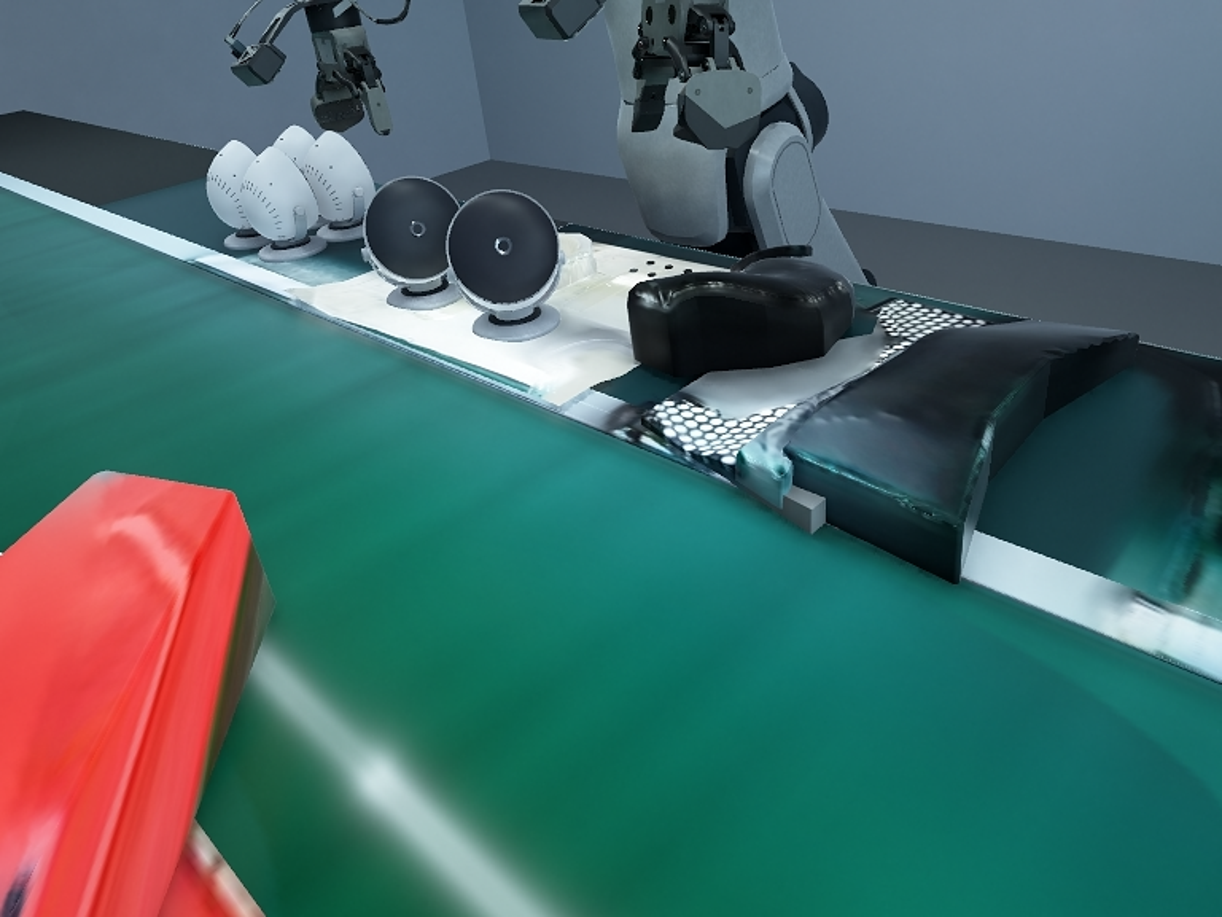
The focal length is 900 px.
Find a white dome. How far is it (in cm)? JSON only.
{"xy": [513, 258], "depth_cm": 90.6}
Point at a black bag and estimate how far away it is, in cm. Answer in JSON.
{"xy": [686, 320], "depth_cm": 79.2}
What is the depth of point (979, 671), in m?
0.493
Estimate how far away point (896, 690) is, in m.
0.488
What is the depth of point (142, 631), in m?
0.454
